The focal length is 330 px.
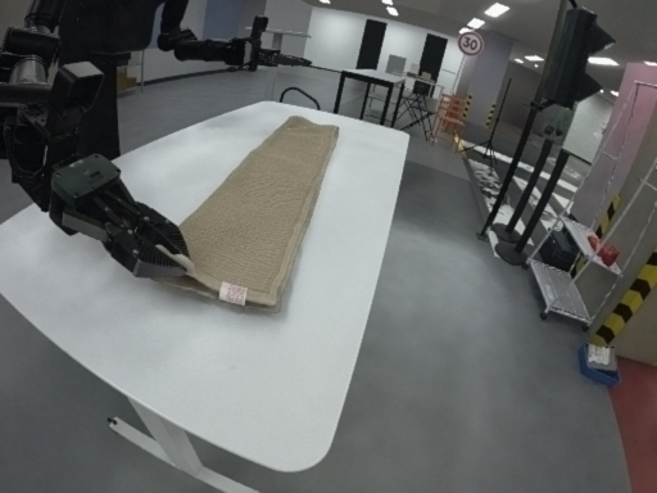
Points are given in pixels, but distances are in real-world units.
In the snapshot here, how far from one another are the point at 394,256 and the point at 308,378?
1.685 metres

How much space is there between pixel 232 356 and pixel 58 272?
0.262m

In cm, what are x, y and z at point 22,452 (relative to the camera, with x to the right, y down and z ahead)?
(-100.0, 67.3, 57.7)

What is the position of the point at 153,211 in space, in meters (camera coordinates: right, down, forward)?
(-0.192, -0.039, 0.323)

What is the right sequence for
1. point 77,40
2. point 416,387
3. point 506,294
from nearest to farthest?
point 77,40 < point 416,387 < point 506,294

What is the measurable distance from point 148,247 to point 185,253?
1.71 inches

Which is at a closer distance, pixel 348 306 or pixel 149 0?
pixel 348 306

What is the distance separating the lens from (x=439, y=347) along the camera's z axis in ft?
4.539

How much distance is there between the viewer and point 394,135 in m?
1.089

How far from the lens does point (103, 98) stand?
0.813m

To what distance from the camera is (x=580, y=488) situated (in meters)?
0.793

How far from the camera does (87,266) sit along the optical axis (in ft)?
1.111

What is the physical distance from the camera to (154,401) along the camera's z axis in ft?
0.765

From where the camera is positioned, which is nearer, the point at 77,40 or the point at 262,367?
the point at 262,367

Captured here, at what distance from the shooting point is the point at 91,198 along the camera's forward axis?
0.888 feet

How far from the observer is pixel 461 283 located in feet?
5.978

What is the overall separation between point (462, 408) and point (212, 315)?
1180 mm
